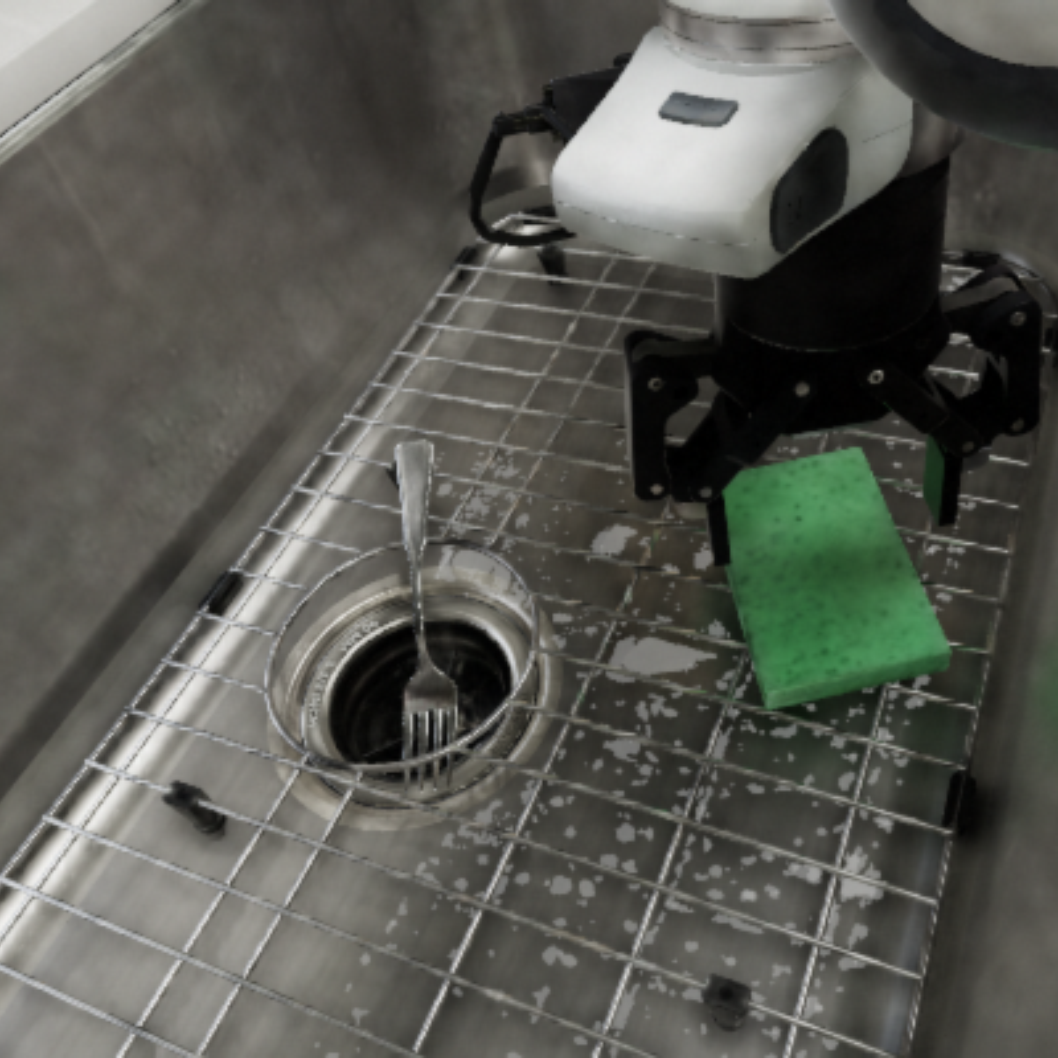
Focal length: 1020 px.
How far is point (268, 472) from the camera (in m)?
0.527
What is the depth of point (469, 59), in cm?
59.9
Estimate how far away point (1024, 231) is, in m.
0.562
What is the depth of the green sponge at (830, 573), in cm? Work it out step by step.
Physical size ≈ 7.7 cm
Edges: (735, 601), (907, 552)
Apparent size = sqrt((907 - 735)^2 + (601 - 552)^2) = 179 px
Distance = focal length * physical size / apparent size = 1020 * 7.7 / 179 = 43.9 cm
